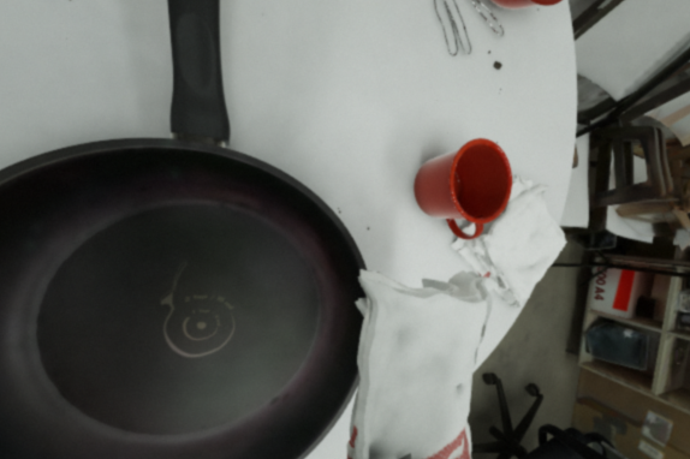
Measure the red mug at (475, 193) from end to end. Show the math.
Physical size ≈ 9.8 cm
Opposite edges: (437, 156), (498, 215)
Apparent size = √((498 - 437)² + (215 - 156)²) = 85 px
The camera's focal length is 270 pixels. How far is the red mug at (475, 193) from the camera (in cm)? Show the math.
Distance = focal length × physical size / apparent size = 270 × 9.8 / 85 = 31.1 cm
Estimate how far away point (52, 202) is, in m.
0.19
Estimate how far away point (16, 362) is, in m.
0.21
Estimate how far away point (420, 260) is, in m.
0.37
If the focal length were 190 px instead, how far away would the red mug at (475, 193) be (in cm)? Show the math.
Distance = focal length × physical size / apparent size = 190 × 9.8 / 85 = 21.9 cm
